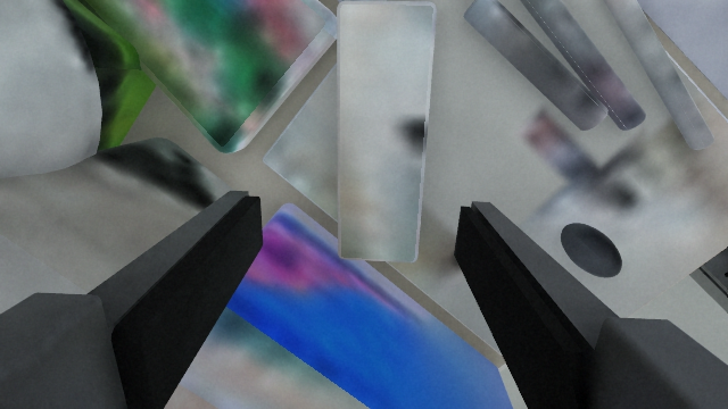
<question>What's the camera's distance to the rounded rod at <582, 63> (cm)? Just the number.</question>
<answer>13.5</answer>
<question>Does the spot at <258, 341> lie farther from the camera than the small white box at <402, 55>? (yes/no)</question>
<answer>no</answer>
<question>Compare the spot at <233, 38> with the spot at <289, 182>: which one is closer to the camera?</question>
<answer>spot at <233, 38></answer>
